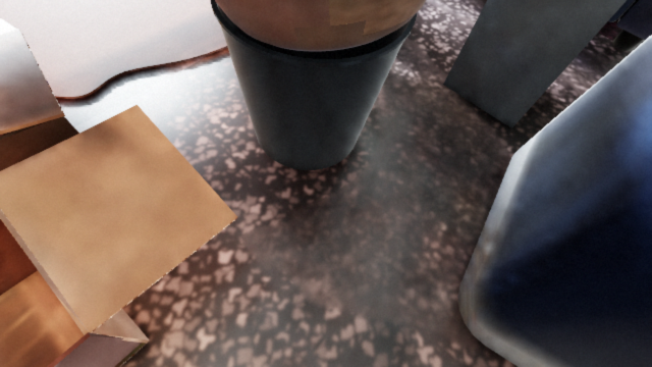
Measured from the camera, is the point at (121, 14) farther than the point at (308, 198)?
yes

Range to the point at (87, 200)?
The distance from the camera to the point at (87, 200) is 0.289 meters.

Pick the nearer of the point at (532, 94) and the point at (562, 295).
Between the point at (532, 94) and the point at (562, 295), the one that comes first in depth is the point at (562, 295).

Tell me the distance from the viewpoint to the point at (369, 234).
The z-distance from the camera to the point at (369, 234) is 0.437 meters.

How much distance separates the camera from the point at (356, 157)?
From the viewpoint of this photo, the point at (356, 157) is 0.498 meters away.

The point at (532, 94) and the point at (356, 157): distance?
distance from the point at (532, 94) to the point at (356, 157) is roughly 0.285 meters

